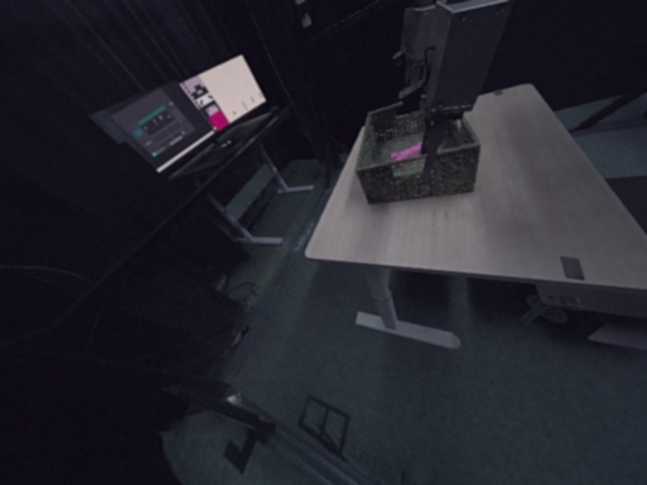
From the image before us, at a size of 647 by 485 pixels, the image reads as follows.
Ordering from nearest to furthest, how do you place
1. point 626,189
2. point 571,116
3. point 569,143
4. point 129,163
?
point 569,143 → point 626,189 → point 129,163 → point 571,116

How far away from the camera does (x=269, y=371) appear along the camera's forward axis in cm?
97.3

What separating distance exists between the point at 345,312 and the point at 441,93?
0.98 m

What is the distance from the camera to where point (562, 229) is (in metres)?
0.34

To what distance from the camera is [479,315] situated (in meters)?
0.81

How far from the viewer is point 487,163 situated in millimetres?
501

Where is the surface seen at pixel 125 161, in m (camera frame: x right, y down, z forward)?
(-0.963, -0.397, 0.926)

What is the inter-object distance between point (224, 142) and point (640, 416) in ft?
7.20

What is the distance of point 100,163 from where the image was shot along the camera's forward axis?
2.950 ft

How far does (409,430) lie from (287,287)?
89.3 cm

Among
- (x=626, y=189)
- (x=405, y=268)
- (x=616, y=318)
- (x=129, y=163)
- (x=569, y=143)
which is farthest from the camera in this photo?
(x=129, y=163)

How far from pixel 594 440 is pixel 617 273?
0.66m

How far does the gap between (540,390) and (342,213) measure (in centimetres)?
87.2

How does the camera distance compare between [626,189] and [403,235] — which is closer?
[403,235]

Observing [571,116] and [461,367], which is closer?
[461,367]

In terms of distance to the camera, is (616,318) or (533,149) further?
(616,318)

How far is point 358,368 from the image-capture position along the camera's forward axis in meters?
0.84

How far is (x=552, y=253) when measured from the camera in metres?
0.32

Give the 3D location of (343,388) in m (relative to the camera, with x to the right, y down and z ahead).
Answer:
(0.085, 0.628, 0.817)

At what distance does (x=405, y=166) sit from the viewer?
603 mm

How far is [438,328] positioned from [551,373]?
13.09 inches

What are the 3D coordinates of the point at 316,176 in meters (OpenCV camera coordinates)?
(-0.074, -0.742, 2.128)

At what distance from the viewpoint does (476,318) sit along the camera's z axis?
2.635ft
